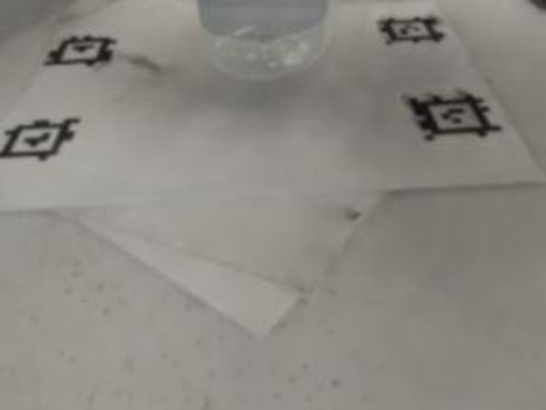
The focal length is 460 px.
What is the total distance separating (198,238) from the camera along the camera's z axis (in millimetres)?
198

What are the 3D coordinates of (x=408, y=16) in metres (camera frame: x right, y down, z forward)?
(0.093, -0.128, 0.358)

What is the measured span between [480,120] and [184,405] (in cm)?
20.8

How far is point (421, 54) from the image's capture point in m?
0.314

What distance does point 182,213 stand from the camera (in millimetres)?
209

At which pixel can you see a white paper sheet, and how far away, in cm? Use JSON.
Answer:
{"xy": [378, 97], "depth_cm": 27.7}

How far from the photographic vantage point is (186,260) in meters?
0.188

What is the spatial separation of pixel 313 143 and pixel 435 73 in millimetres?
101

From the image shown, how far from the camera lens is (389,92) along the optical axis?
0.922 feet

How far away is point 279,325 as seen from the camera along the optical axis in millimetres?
167

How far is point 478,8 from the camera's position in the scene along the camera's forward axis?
0.369m

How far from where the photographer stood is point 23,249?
0.642ft

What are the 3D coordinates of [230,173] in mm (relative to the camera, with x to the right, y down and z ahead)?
(-22, -13, 228)

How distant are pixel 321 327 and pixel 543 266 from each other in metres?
0.093
